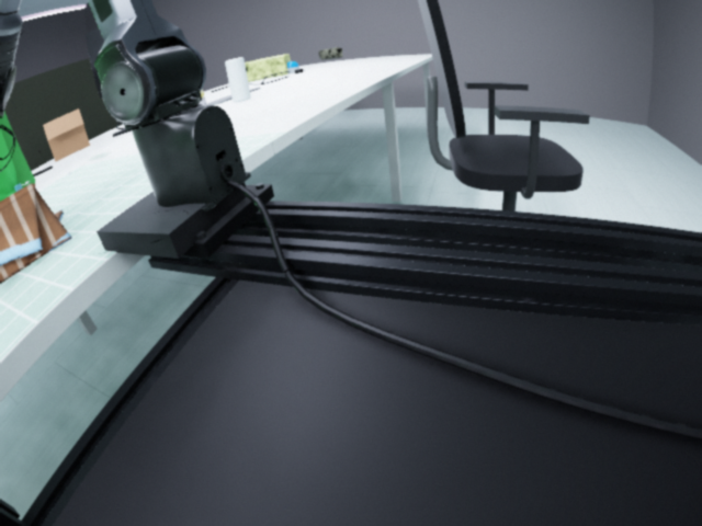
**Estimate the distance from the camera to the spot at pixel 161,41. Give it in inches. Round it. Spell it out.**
Eleven inches

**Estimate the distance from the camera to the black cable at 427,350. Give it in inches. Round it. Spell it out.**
Eight inches

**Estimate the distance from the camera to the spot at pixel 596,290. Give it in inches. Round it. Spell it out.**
Eight inches

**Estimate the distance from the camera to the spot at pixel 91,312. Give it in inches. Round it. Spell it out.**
Fifty-nine inches

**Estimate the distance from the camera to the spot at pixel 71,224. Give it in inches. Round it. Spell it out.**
Sixteen inches

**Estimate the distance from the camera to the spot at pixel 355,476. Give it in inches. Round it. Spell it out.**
Six inches

